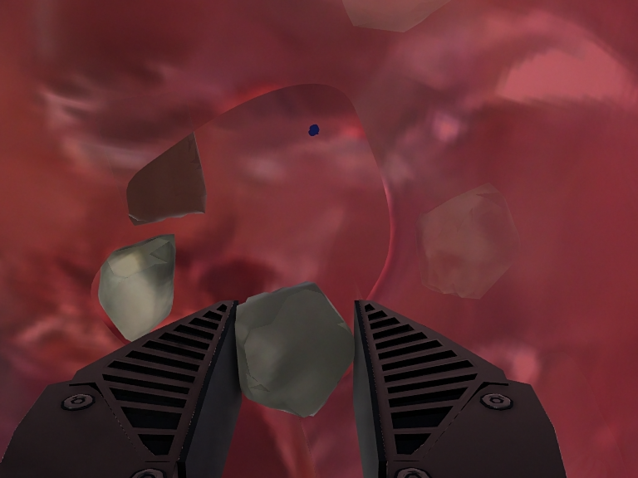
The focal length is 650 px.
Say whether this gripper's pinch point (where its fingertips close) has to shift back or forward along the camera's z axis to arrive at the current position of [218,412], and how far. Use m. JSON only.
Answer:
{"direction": "back", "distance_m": 0.031}

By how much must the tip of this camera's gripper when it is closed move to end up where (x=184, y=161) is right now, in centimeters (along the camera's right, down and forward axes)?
(-2.9, -4.8, 0.6)

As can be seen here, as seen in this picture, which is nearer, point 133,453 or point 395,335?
point 133,453

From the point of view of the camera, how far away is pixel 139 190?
165 mm

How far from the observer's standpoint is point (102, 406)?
111mm

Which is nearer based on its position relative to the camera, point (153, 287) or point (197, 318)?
point (197, 318)

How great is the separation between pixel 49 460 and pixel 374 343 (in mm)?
64

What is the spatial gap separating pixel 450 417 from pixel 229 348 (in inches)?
2.17

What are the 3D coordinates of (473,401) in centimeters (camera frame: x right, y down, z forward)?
(2.7, 2.8, 11.3)

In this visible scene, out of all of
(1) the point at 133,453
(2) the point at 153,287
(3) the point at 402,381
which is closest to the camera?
(1) the point at 133,453

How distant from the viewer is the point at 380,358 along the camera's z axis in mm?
130

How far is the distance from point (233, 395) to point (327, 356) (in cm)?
2.3

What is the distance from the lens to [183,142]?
165 millimetres

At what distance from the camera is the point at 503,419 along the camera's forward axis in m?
0.107

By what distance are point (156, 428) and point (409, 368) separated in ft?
0.156

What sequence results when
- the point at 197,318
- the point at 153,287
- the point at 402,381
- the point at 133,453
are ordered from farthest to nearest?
the point at 153,287
the point at 197,318
the point at 402,381
the point at 133,453

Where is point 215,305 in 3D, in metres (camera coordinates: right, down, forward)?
(-0.024, 0.016, 0.154)

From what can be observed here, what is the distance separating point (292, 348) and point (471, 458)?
0.195ft

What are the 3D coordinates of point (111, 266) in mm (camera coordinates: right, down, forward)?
(-57, 8, 181)

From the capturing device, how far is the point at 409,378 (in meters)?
0.120

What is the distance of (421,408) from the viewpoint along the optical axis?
0.110 metres

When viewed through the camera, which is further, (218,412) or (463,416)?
(218,412)

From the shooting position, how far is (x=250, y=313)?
0.149 m

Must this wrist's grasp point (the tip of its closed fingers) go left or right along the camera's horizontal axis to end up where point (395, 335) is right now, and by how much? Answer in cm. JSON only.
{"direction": "right", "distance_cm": 2.2}

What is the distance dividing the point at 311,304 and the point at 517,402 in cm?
5.3

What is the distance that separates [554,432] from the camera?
0.103m

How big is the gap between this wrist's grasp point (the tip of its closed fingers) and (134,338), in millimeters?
54
